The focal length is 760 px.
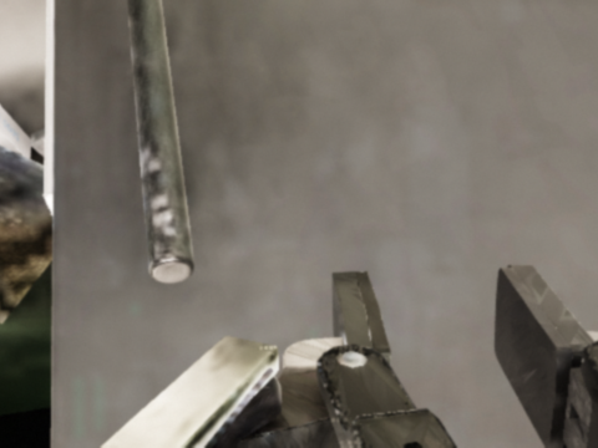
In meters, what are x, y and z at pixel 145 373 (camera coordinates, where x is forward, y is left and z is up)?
(0.209, 0.043, -0.042)

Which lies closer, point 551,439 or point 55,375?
point 551,439

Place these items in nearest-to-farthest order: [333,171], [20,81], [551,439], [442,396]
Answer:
[551,439] < [442,396] < [333,171] < [20,81]

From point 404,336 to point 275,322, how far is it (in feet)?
0.122

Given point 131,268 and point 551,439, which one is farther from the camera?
point 131,268

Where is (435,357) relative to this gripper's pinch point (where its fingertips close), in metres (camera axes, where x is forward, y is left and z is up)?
(0.044, -0.009, -0.019)

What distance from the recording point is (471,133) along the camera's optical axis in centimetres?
26.5

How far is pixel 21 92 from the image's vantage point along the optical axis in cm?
45.9

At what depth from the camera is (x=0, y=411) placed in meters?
0.795

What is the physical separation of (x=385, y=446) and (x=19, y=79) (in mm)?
415

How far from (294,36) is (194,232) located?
9.9 cm

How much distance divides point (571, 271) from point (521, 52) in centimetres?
9.9

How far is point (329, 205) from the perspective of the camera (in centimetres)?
24.5

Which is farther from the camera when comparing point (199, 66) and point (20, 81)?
point (20, 81)

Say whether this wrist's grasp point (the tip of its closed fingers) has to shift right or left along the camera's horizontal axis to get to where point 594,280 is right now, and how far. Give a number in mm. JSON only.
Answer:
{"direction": "right", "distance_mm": 60}

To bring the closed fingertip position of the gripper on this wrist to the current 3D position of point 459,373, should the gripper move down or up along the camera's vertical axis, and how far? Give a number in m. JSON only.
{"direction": "down", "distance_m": 0.023}

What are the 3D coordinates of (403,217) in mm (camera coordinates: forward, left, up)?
(243, -33, 2)

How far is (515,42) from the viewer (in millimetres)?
294

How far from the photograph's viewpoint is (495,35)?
0.973 ft

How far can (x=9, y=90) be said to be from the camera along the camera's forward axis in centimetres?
45.6

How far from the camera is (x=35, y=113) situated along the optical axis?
1.558 ft

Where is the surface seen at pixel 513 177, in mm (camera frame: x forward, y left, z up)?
(254, -72, 16)

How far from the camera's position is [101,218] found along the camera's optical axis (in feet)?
0.790

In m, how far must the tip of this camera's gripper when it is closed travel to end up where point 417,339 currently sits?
0.050

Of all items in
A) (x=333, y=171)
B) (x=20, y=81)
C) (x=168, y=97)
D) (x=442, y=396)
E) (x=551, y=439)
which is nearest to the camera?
(x=551, y=439)

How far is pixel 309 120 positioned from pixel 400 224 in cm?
5.4

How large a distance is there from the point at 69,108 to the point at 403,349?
0.146m
